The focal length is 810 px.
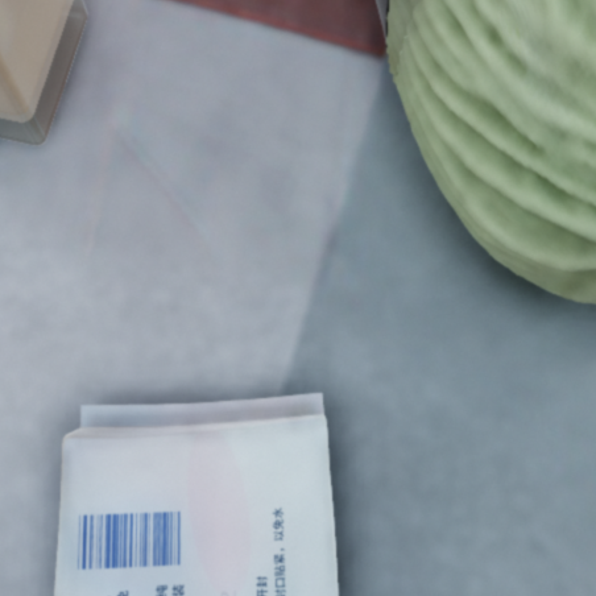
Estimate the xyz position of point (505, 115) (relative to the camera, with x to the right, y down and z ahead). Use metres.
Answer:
(0.028, -0.024, 0.110)

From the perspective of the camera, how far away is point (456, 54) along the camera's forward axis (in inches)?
4.47

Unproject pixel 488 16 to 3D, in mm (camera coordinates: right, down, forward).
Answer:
(25, -37, 109)

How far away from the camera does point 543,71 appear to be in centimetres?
10.6

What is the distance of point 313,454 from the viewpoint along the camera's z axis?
12.5 centimetres

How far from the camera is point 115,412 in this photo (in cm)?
13.6

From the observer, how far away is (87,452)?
12.3 cm

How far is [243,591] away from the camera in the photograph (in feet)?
0.387

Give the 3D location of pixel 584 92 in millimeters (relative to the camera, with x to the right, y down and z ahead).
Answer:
(36, -26, 105)

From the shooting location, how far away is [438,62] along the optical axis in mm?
117

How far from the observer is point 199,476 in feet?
0.401

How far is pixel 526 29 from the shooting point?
0.348ft
